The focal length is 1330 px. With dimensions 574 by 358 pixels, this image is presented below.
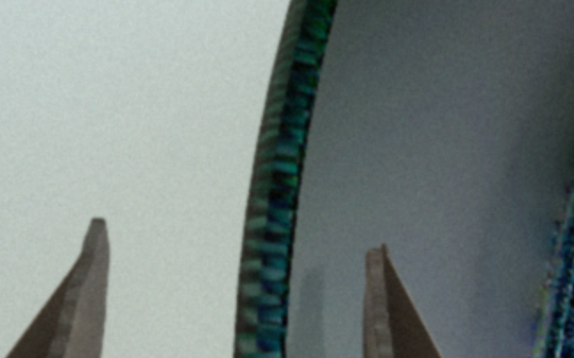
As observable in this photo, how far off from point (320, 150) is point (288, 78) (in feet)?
0.12

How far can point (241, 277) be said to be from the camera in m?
0.14

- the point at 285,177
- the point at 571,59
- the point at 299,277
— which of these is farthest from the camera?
the point at 571,59

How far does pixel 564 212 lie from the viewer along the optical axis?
9.83 inches

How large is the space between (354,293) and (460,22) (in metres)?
0.05

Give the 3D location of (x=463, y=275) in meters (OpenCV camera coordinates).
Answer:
(0.031, 0.017, 0.236)

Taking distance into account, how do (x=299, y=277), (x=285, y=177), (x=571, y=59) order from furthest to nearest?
(x=571, y=59)
(x=299, y=277)
(x=285, y=177)

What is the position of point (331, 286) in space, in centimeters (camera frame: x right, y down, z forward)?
(0.6, 1.5, 18.7)

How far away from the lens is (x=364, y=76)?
19.0cm

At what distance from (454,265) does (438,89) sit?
34 mm

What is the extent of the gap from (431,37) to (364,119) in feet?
0.08

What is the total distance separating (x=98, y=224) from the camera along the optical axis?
0.475ft

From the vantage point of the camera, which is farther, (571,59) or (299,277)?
(571,59)

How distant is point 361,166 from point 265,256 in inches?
2.41

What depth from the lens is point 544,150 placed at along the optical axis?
24.9 centimetres

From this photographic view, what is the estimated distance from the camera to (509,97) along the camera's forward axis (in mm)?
240

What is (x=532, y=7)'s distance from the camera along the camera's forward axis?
0.24 meters

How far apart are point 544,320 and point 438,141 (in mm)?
47

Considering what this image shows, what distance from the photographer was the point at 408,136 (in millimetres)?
210

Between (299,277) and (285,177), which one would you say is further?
(299,277)

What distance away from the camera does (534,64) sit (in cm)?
24.4

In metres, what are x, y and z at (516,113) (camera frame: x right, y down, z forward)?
(0.042, -0.012, 0.244)
